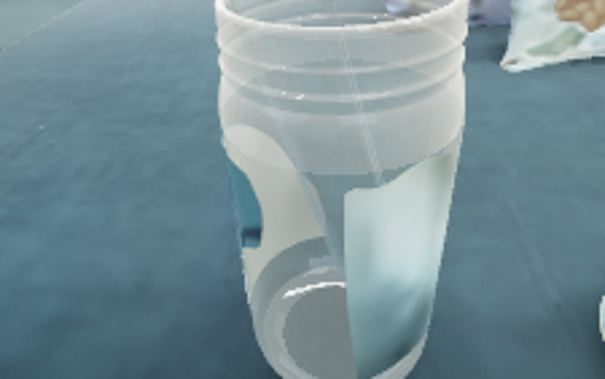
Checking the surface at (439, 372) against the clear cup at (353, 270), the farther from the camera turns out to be the surface at (439, 372).
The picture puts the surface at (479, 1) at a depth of 15 inches.
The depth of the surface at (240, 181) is 4 inches.
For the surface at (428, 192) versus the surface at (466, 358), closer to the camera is the surface at (428, 192).
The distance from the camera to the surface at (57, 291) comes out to 7 inches.
